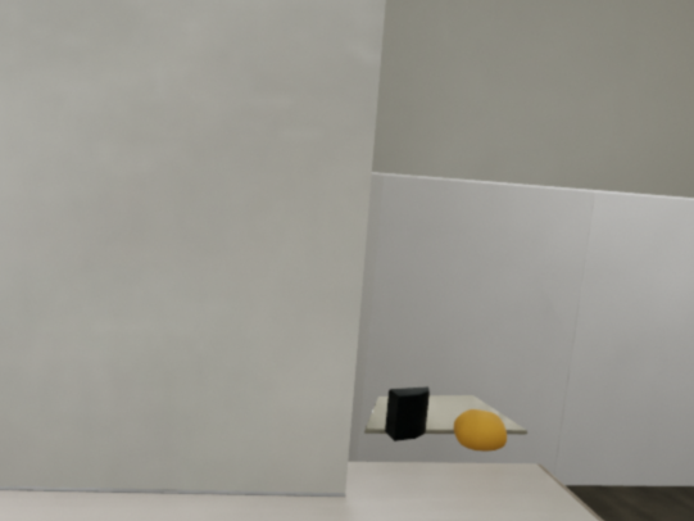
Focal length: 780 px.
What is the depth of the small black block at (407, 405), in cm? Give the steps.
Real span ≈ 2.9 cm
Edges: (404, 440), (409, 387)
Span in the image = √((409 − 404)² + (440 − 387)²) = 53 px
Depth = focal length × real span ÷ span in the image = 780 × 2.9 ÷ 53 = 42.7 cm
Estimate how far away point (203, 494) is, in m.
0.34
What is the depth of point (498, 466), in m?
0.41
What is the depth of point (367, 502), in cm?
34.9
